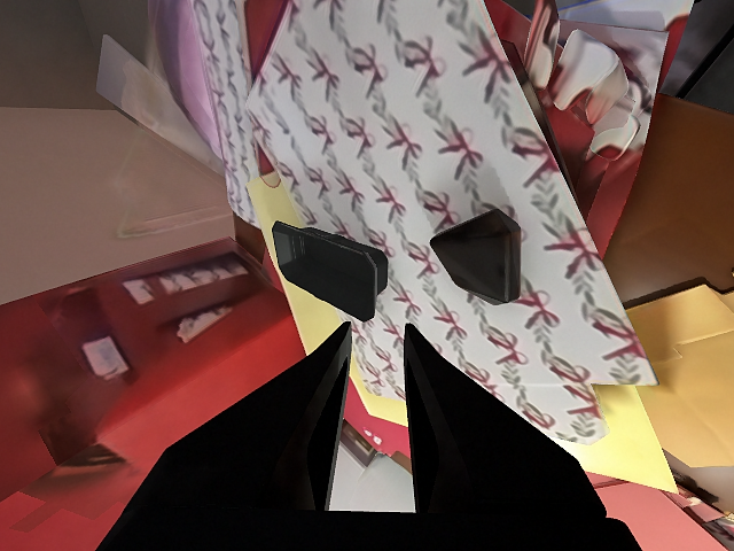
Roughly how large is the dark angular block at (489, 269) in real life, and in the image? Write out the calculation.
Real span ≈ 4.4 cm
Edge pixels: (468, 220), (504, 304)
Span in pixels = √((504 − 468)² + (304 − 220)²) = 91 px
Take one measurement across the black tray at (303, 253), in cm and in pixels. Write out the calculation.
Real span ≈ 5.3 cm
Edge pixels: (313, 295), (338, 235)
Span in pixels = √((338 − 313)² + (295 − 235)²) = 65 px
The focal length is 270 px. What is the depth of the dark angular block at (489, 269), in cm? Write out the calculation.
Distance = focal length × real span / span in pixels = 270 × 4.4 / 91 = 13.1 cm
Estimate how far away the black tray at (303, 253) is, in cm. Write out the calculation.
Distance = focal length × real span / span in pixels = 270 × 5.3 / 65 = 22.0 cm
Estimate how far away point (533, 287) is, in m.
0.13
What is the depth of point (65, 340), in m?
0.28
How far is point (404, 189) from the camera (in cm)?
15.9
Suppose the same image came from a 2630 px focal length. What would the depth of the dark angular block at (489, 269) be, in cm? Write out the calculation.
Distance = focal length × real span / span in pixels = 2630 × 4.4 / 91 = 127.2 cm
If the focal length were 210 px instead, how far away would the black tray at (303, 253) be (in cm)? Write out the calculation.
Distance = focal length × real span / span in pixels = 210 × 5.3 / 65 = 17.1 cm
